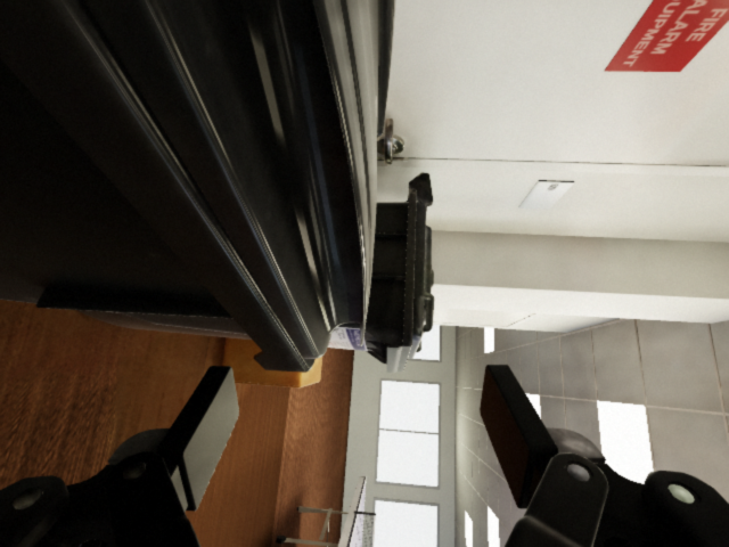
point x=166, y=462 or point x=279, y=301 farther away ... point x=279, y=301
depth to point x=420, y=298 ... 38 inches
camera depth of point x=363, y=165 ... 7 inches
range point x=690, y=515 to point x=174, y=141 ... 6 inches
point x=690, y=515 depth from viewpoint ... 3 inches
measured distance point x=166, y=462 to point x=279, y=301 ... 5 inches
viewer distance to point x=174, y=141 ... 5 inches
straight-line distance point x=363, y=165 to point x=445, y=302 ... 74 inches
